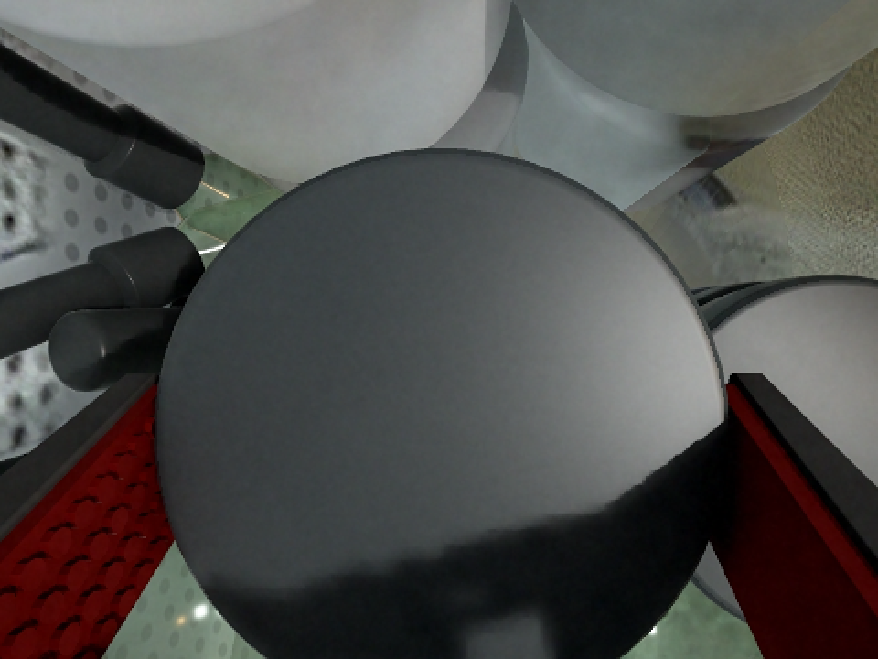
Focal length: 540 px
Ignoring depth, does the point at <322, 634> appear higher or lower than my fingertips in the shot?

lower

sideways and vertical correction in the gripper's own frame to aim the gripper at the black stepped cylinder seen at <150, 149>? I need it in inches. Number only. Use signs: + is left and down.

+3.1, -1.2

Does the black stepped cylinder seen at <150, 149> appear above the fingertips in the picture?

yes

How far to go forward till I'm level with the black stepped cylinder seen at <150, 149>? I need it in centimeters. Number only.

6.9

